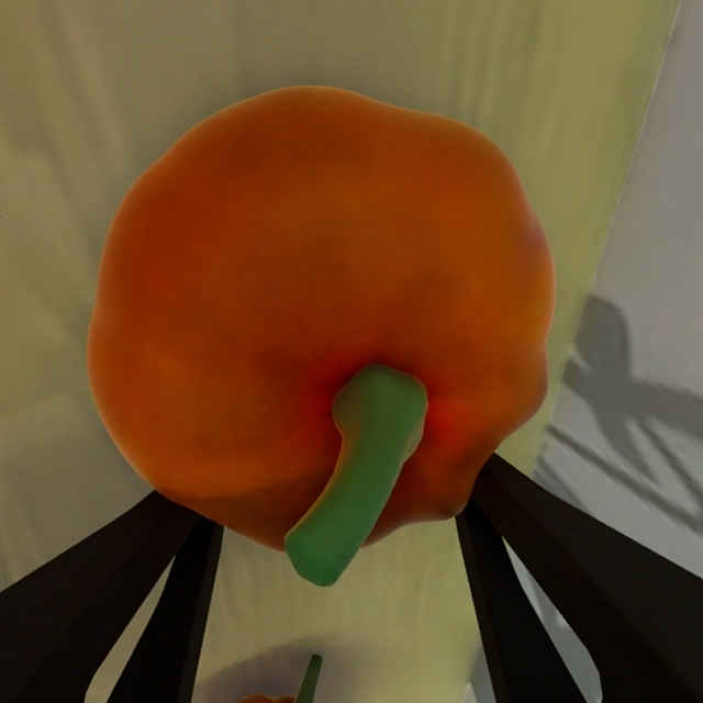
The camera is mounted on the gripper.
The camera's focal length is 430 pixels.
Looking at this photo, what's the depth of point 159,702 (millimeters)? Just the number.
79
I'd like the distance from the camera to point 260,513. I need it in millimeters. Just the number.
65
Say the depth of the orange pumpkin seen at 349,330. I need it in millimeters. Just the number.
56
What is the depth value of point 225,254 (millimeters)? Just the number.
50
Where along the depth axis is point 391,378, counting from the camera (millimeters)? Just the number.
60
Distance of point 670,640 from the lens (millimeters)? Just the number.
44
